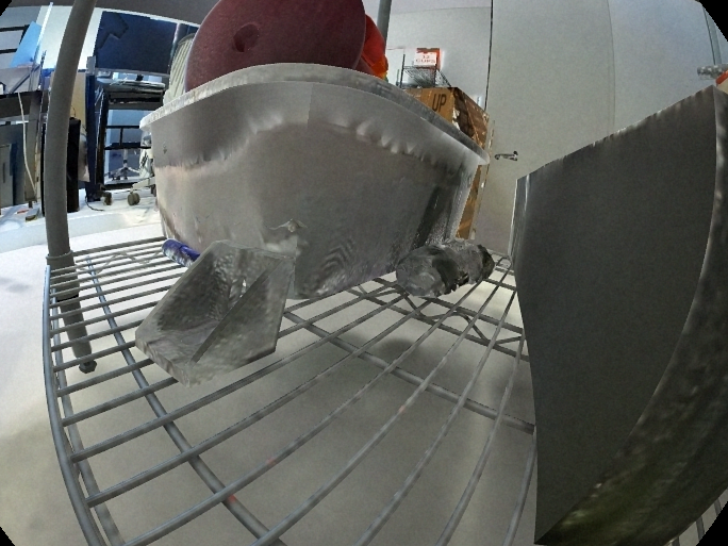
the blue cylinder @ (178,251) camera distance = 22.2 cm
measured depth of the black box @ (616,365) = 5.4 cm
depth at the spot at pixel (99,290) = 16.4 cm
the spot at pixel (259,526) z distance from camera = 6.1 cm
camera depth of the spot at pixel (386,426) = 10.7 cm
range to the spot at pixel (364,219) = 19.5 cm
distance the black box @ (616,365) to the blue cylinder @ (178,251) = 28.0 cm
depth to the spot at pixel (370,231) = 20.7 cm
